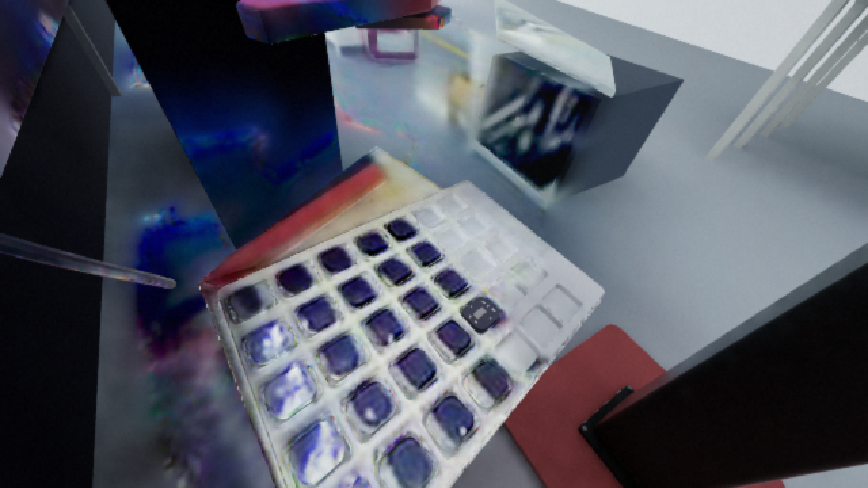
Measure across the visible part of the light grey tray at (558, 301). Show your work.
True size ≈ 47.1 cm
Opposite edges: (259, 420), (587, 276)
Apparent size = sqrt((587 - 259)^2 + (420 - 276)^2) = 358 px
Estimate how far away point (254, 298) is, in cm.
39.5
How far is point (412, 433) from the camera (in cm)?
32.7
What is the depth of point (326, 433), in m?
0.305
